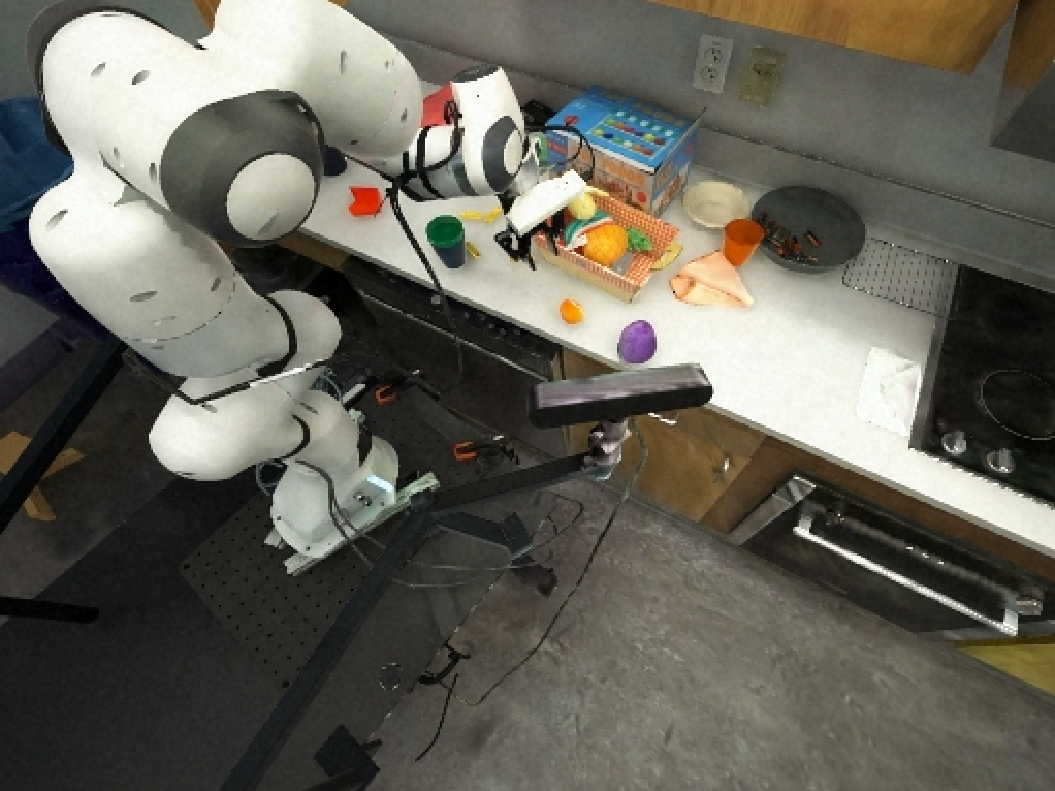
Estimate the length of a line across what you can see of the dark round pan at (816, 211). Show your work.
True size ≈ 25.5 cm
Opposite edges: (751, 211), (862, 248)
Size in the image = √((862 − 751)² + (248 − 211)²) = 117 px
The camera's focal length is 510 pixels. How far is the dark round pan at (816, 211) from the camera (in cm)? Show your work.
Depth = focal length × true size ÷ size in the image = 510 × 25.5 ÷ 117 = 111.2 cm
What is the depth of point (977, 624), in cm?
117.7
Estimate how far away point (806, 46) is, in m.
0.997
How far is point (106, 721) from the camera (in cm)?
78.3
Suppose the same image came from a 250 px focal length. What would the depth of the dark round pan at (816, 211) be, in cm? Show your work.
Depth = focal length × true size ÷ size in the image = 250 × 25.5 ÷ 117 = 54.5 cm
